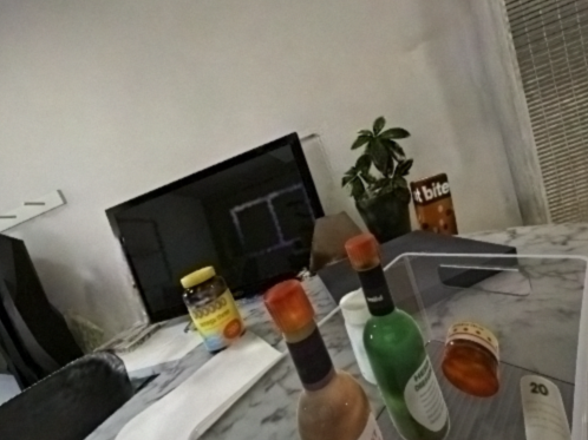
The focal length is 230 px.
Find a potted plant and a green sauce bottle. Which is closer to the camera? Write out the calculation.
Potted plant: at (378, 217), depth ~ 75.4 cm
Green sauce bottle: at (390, 341), depth ~ 17.4 cm
Compare the depths: 17.4 < 75.4
Answer: green sauce bottle
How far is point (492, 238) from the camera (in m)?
0.497
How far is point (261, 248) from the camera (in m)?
0.960
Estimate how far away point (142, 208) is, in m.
1.024
